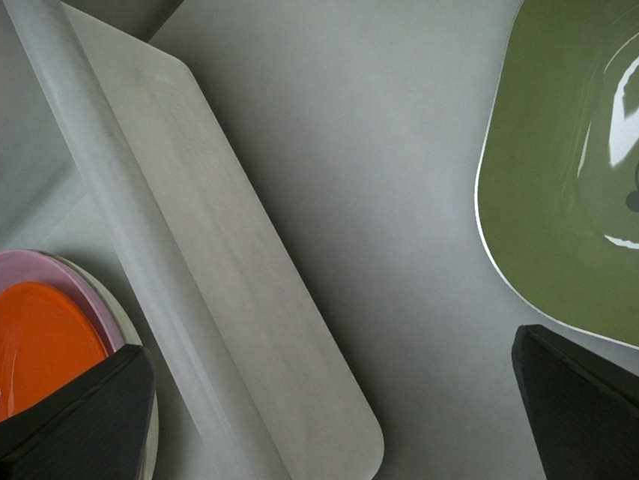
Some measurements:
Prompt: Let me check the distance from pixel (7, 199) to the beige round plate at (126, 324).
Response: 130 mm

Prompt: Depth estimate for the beige round plate at (126, 324), please.
Response: 389 mm, roughly.

Prompt: Can you tell me whether pixel (7, 199) or pixel (301, 462) is closer to the camera?
Response: It looks like pixel (301, 462) is nearer.

Prompt: pixel (567, 175) further than 600 mm from cam
Response: No

Prompt: Checking: how far is pixel (94, 209) from my camera right now?
Response: 433 mm from the camera.

Prompt: Compute the depth of pixel (469, 405) in camera coordinates.
Response: Approximately 307 mm.

